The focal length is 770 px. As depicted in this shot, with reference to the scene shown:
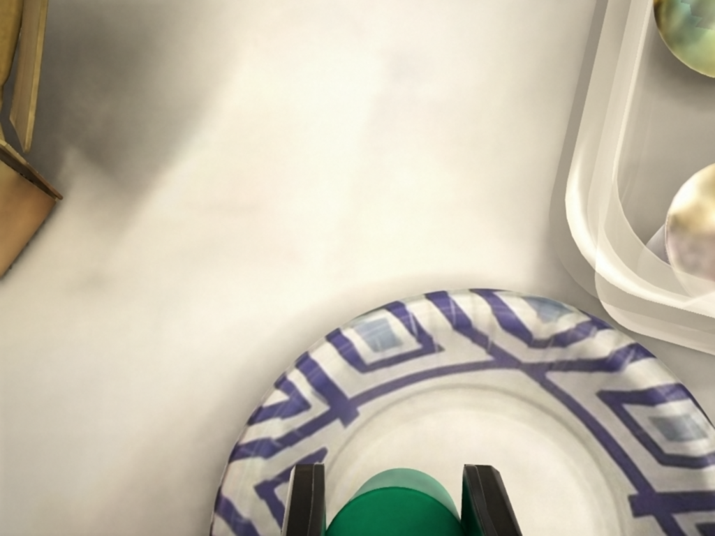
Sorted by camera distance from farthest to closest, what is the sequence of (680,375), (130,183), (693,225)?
(130,183)
(680,375)
(693,225)

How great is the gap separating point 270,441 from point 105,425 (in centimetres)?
7.3

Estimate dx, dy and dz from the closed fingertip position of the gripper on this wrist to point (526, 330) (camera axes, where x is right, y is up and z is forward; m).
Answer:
(0.041, 0.030, 0.067)

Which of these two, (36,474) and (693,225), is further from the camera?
(36,474)

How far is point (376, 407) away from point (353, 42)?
0.445 feet

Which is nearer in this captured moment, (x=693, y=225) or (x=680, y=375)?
(x=693, y=225)

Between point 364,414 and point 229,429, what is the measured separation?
4.7cm

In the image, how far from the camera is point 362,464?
0.821ft

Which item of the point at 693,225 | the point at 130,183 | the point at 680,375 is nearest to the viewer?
the point at 693,225

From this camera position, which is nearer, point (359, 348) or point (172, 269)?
point (359, 348)

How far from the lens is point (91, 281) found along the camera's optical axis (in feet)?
0.888

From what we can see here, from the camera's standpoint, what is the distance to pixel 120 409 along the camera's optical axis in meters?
0.260

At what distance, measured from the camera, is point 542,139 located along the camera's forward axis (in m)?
0.276

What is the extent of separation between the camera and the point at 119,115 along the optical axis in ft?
0.934

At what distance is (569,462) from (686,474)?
0.040m

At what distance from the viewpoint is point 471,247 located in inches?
10.55

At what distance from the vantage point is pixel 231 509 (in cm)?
21.3

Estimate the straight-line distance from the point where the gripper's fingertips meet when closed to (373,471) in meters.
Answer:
0.095

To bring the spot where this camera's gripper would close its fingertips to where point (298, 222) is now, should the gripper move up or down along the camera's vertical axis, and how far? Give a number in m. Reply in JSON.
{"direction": "up", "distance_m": 0.064}

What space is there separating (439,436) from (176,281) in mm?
105

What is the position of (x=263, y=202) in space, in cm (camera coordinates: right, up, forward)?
(-3.3, 2.3, 27.5)

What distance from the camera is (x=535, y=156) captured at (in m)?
0.275

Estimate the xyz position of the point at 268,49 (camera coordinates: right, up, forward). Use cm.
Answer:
(-3.3, 8.1, 28.8)

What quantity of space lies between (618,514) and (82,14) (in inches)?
10.27

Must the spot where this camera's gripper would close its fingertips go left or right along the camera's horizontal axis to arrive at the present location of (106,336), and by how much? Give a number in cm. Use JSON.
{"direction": "left", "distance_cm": 9.4}

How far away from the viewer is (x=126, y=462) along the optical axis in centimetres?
25.6

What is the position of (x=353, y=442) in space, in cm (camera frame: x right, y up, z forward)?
(-0.1, -5.6, 24.9)
